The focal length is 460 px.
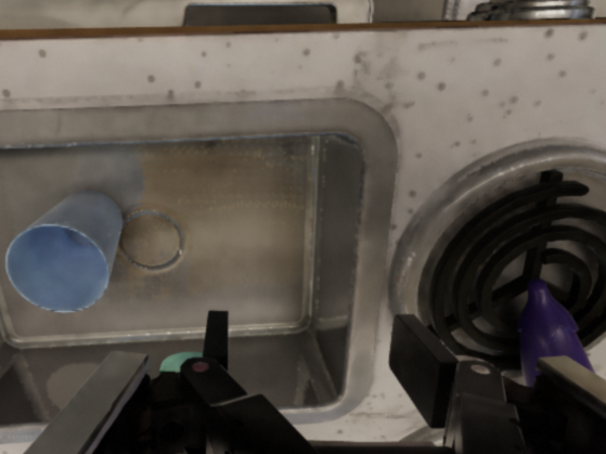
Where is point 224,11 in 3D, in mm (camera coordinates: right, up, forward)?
(-123, 314, 680)

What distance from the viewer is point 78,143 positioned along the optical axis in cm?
18.3

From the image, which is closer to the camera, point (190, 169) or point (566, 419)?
point (566, 419)

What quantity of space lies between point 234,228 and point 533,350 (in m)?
0.172

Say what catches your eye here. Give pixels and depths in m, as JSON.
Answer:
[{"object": "blue cup", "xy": [74, 235], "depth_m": 0.267}]

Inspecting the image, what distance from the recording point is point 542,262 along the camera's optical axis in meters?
0.233

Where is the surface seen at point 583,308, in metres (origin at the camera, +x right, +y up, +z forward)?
(0.139, -0.043, 0.251)

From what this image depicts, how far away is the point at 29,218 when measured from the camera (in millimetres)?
259

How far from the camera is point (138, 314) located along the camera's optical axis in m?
0.298

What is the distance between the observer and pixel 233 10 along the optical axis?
0.682 m

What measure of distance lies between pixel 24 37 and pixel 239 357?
214 millimetres

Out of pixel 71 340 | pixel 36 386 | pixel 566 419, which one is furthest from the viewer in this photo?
pixel 71 340

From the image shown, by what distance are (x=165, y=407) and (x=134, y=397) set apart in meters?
0.011

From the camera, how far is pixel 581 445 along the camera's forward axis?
0.367 feet

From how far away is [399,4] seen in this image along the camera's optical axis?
2.379ft

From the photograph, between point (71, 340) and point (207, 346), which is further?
point (71, 340)

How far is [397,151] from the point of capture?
8.37 inches

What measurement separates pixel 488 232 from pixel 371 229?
53mm
